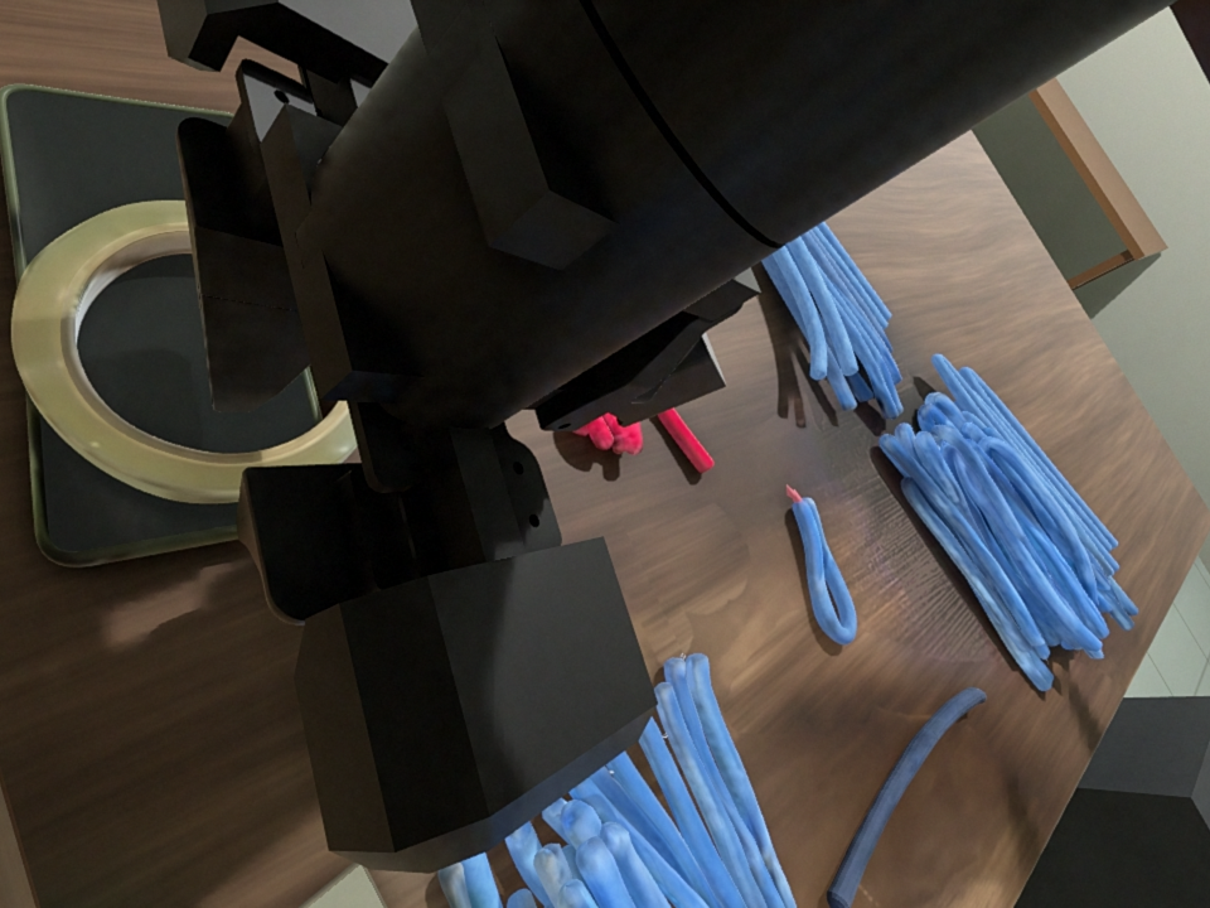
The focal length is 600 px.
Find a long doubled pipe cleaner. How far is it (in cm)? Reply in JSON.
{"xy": [958, 497], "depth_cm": 36.0}
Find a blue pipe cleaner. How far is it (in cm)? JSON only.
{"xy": [676, 730], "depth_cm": 23.0}
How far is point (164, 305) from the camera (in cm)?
19.5
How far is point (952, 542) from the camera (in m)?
0.361
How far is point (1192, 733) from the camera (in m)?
0.467
